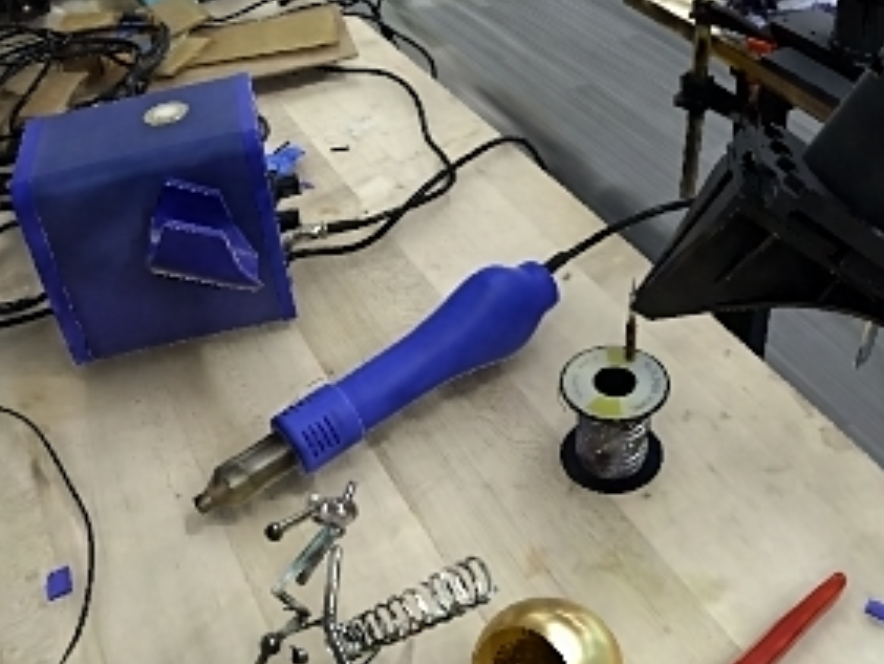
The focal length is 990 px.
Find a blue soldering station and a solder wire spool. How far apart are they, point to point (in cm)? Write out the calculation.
Blue soldering station: at (196, 218), depth ≈ 53.9 cm
Solder wire spool: at (618, 388), depth ≈ 50.5 cm
Gap in the image plane ≈ 24.8 cm
Depth gap = 53.9 − 50.5 = 3.4 cm
Straight-line distance = √(gap in the image plane² + depth gap²) = √(24.8² + 3.4²) = 25.0 cm
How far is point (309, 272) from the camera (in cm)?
66.8
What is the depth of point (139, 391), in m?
0.580
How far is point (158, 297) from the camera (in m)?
0.582
